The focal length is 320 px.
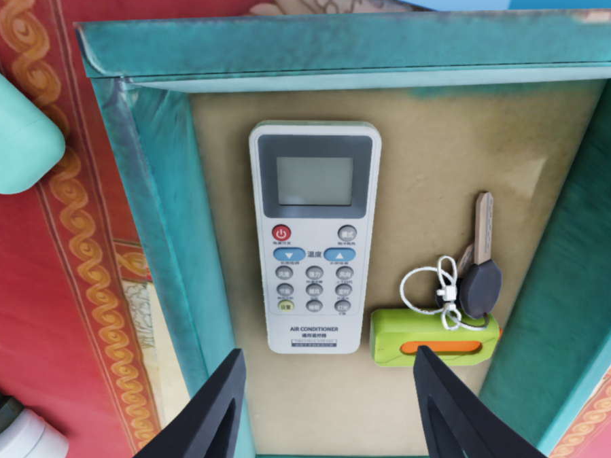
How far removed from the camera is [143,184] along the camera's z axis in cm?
9.9

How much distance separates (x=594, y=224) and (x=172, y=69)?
0.561 feet

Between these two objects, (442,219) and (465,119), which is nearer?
(465,119)

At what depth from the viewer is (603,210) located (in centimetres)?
12.6

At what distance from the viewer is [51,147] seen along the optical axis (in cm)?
13.4

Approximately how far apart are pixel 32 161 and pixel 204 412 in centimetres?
12.4

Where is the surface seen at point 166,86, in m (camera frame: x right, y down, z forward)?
(-0.043, -0.044, 0.099)

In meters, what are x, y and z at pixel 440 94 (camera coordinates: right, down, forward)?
(0.057, -0.056, 0.129)

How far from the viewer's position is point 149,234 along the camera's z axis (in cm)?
10.7

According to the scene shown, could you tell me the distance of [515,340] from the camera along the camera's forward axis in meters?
0.185

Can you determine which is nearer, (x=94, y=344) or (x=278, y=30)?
(x=278, y=30)

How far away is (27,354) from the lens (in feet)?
0.732

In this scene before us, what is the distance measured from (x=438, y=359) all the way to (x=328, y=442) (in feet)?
0.722

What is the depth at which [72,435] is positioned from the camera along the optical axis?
10.77 inches

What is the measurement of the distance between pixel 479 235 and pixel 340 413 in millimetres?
178

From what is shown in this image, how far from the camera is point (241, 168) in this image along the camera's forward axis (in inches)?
5.84

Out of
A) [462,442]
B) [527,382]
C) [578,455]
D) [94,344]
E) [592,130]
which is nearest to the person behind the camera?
[462,442]
